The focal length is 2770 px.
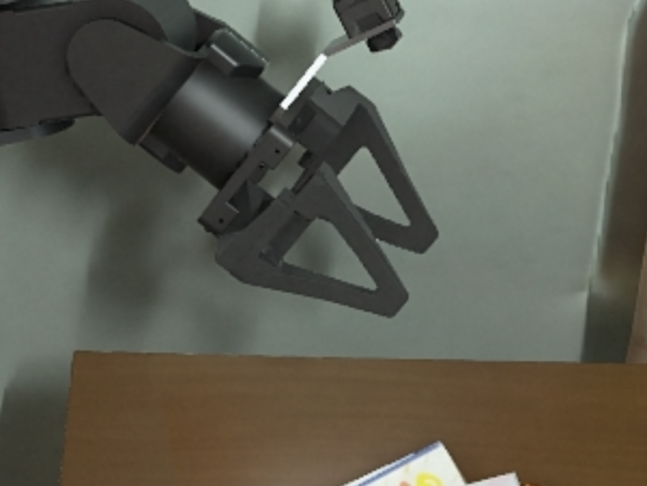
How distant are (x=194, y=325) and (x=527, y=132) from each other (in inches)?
12.14

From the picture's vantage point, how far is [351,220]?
1.294 m

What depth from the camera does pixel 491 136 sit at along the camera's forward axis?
1.644 meters

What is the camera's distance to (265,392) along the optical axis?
1574 millimetres

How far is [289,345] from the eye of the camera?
185.0 centimetres

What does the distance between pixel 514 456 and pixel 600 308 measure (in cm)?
26.8

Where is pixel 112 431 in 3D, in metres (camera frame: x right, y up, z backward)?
(-0.118, -0.106, -1.560)

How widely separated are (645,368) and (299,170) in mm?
251

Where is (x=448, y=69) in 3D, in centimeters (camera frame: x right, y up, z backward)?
(7.2, 10.0, -159.3)

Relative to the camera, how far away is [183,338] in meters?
1.848

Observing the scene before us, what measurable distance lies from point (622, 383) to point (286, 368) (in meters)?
0.192

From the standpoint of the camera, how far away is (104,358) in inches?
62.48

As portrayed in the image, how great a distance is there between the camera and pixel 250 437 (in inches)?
61.32

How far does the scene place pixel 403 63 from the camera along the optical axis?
5.214 ft

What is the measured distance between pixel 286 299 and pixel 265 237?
1.673ft

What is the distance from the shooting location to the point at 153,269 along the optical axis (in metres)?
1.780

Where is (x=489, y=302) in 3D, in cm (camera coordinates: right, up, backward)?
(10.8, -3.8, -179.5)
